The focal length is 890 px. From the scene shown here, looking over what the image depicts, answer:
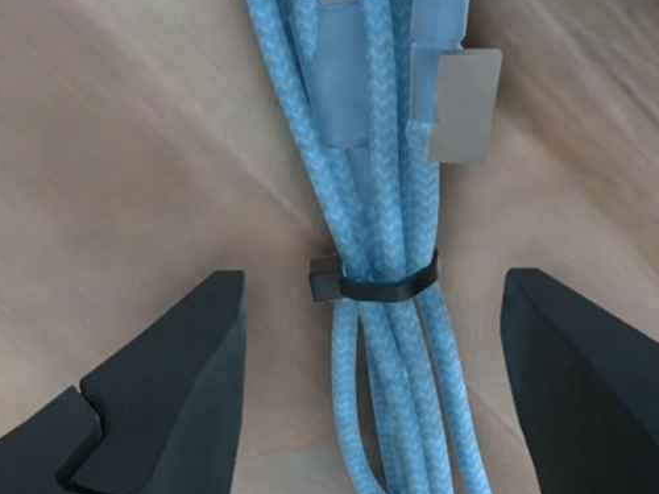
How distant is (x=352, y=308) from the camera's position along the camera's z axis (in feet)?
0.391

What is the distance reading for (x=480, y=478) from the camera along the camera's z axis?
0.432ft

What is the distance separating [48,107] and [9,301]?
31 millimetres

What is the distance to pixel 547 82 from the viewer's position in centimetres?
11.5

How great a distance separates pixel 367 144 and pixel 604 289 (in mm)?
45

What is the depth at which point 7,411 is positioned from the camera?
0.459 ft

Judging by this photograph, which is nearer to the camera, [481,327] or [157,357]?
[157,357]

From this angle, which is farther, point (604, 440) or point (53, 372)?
point (53, 372)

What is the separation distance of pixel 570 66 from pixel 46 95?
0.067 metres

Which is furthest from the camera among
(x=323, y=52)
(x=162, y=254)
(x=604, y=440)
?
(x=162, y=254)

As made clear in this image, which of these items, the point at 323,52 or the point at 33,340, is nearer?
the point at 323,52

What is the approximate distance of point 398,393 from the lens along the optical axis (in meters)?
0.119

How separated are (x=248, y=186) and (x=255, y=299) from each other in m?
0.018

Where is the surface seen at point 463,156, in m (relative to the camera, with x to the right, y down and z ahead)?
(0.015, -0.010, 0.098)

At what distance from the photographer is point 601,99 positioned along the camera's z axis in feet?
0.380

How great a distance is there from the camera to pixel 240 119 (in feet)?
0.385

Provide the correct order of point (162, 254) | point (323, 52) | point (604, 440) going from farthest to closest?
point (162, 254) > point (323, 52) > point (604, 440)

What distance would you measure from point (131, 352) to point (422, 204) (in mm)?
40

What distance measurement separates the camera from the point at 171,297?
0.130 meters

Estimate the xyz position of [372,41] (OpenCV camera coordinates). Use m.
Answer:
(0.005, -0.023, 0.100)

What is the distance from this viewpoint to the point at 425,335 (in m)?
0.133

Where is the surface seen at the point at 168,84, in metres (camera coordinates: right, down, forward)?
(-0.021, -0.021, 0.115)

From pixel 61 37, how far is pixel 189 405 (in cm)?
5.6
